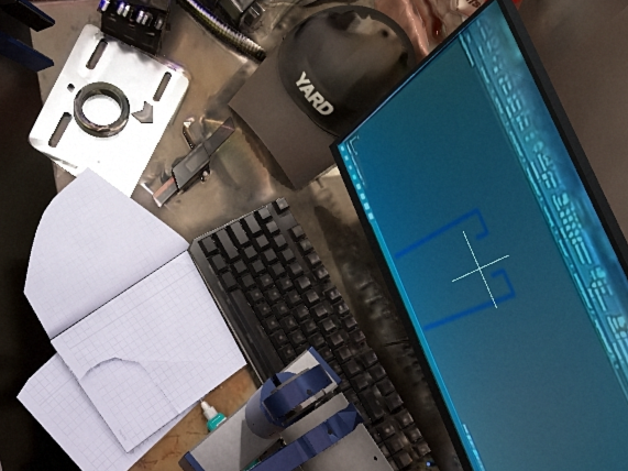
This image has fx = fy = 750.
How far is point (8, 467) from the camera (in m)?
1.53
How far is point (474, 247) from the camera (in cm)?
72.2
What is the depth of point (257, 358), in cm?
89.5
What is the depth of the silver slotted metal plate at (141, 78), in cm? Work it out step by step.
True span ≈ 14.5 cm
Opposite edges: (54, 85), (159, 140)
Apparent span = sqrt((159 - 54)^2 + (140 - 85)^2) = 119 px
Distance from the camera = focal length * true span / apparent span = 750 * 14.5 / 119 = 91.4 cm
